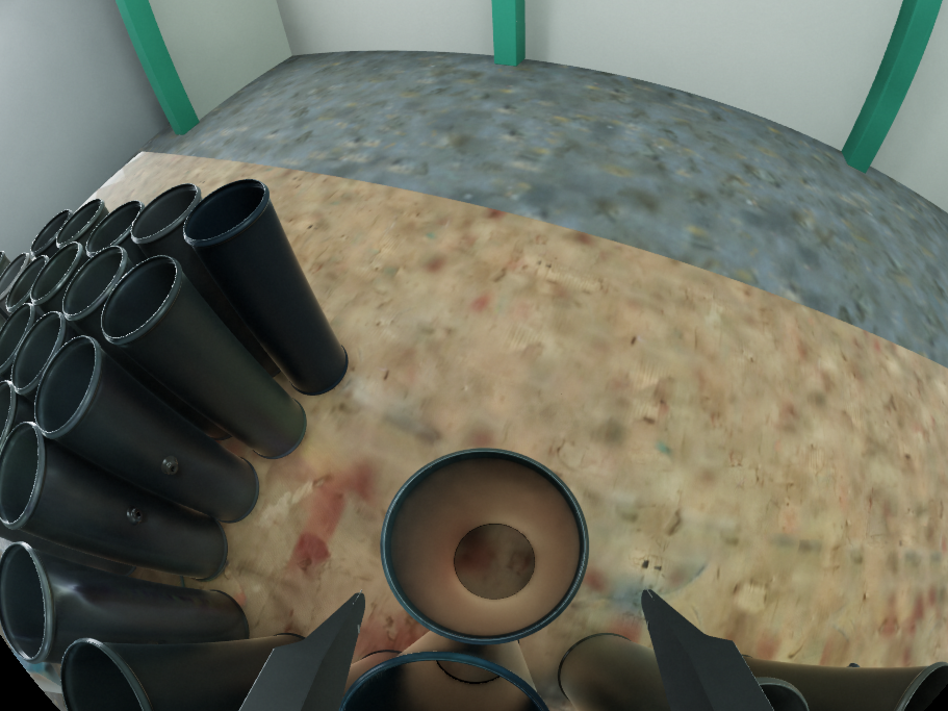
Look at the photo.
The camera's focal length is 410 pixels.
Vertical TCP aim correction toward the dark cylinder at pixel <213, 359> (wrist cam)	Up
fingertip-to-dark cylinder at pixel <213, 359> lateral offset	Left by 23.9 centimetres
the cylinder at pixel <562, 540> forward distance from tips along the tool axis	9.3 centimetres
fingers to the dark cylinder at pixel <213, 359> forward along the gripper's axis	18.9 centimetres
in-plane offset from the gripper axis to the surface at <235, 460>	Left by 29.2 centimetres, down by 10.3 centimetres
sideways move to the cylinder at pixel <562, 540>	Right by 3.6 centimetres
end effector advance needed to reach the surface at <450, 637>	2.0 centimetres
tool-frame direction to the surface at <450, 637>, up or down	Down
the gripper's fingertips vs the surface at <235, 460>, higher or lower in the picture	Lower
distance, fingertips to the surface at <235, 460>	40.8 centimetres
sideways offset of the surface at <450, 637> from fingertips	Left by 2.0 centimetres
